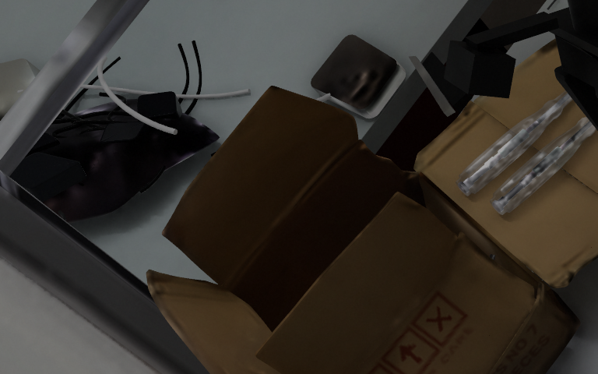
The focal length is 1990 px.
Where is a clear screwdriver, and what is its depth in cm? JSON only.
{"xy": [482, 164], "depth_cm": 131.0}
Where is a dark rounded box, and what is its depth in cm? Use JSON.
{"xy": [353, 76], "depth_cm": 147.5}
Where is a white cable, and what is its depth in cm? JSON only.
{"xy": [122, 105], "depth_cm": 143.7}
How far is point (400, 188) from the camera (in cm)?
134.7
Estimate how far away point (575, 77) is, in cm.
114.2
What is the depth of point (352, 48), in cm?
149.0
